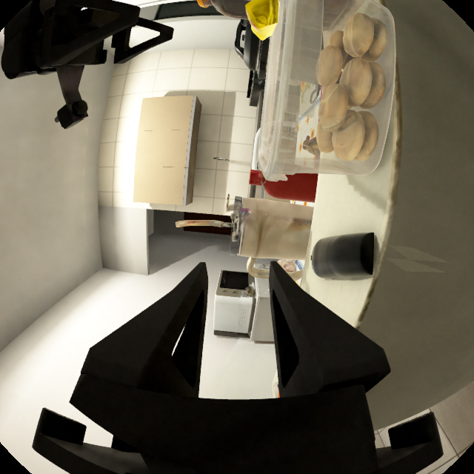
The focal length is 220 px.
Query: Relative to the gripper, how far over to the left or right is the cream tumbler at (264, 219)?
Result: Right 39 millimetres
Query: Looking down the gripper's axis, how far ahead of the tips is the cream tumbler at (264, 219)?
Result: 203 millimetres
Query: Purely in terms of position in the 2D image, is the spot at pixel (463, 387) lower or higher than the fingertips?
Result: Lower
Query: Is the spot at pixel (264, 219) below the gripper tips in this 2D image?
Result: No
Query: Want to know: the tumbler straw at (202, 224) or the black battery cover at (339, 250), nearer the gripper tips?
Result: The black battery cover
